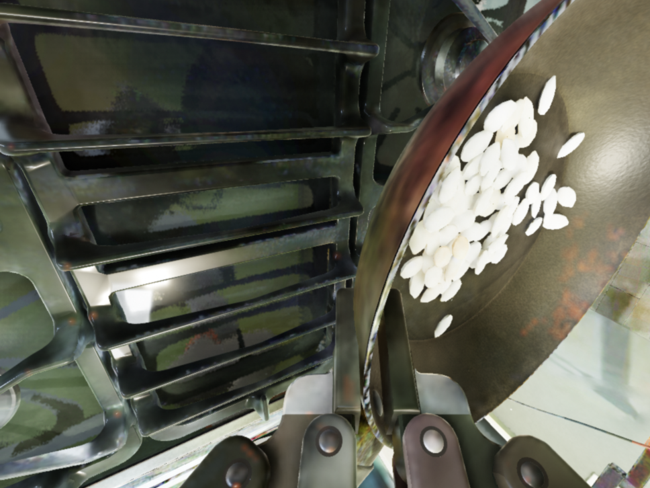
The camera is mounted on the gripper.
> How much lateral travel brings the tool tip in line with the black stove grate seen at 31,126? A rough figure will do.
left by 16 centimeters
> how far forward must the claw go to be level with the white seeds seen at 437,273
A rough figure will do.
about 3 centimeters
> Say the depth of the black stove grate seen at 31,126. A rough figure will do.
about 15 centimeters
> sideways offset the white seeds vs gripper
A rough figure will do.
right by 4 centimeters
